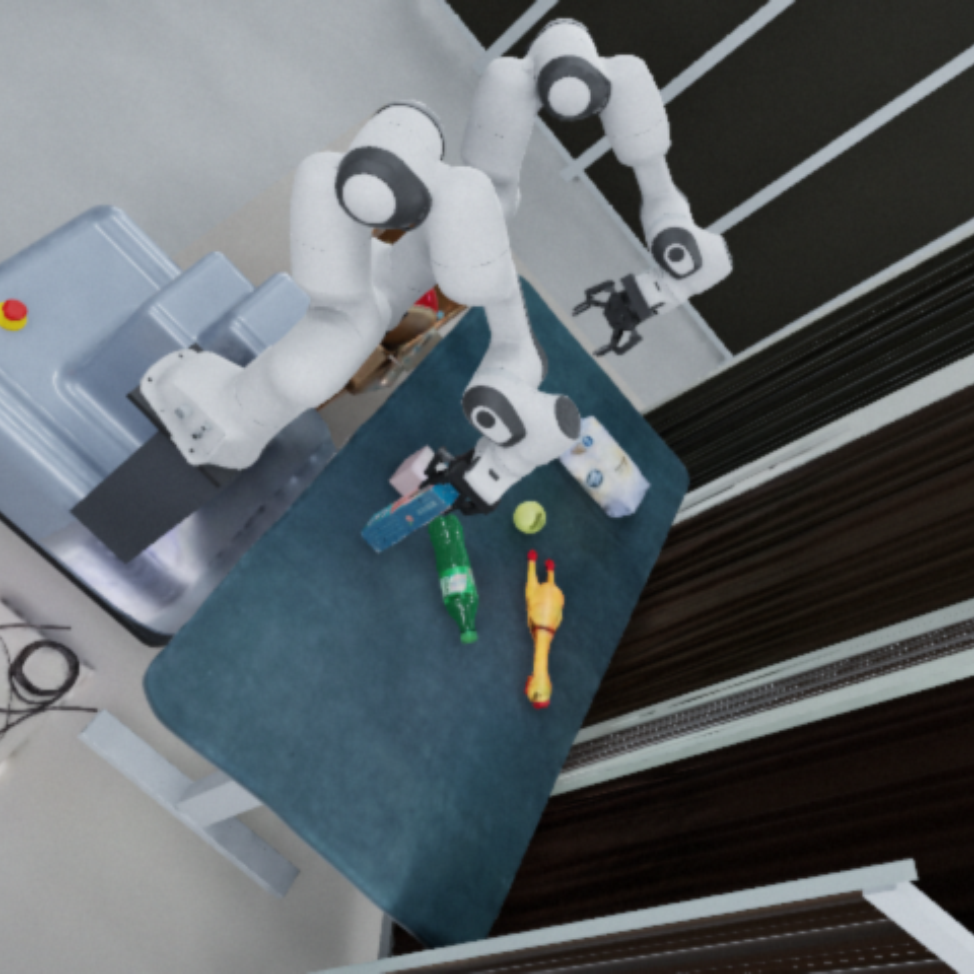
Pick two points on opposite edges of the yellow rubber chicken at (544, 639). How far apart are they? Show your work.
Physical size ≈ 25.4 cm
Endpoints: (544, 582), (544, 708)
Size in the image = 708 - 582 = 126 px
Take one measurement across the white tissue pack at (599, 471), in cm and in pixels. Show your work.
Physical size ≈ 13.2 cm
Endpoints: (583, 486), (624, 450)
Size in the image = √((624 - 583)² + (486 - 450)²) = 55 px
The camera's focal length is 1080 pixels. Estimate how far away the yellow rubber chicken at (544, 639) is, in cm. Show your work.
Depth = focal length · physical size / size in the image = 1080 · 25.4 / 126 = 217.7 cm
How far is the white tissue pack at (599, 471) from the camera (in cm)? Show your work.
Depth = focal length · physical size / size in the image = 1080 · 13.2 / 55 = 259.2 cm
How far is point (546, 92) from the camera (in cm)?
173.4
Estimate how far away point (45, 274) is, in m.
2.154
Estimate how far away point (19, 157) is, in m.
2.601
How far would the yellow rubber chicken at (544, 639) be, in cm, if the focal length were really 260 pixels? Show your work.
Depth = focal length · physical size / size in the image = 260 · 25.4 / 126 = 52.4 cm
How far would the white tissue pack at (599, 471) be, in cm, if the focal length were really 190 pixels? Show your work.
Depth = focal length · physical size / size in the image = 190 · 13.2 / 55 = 45.6 cm
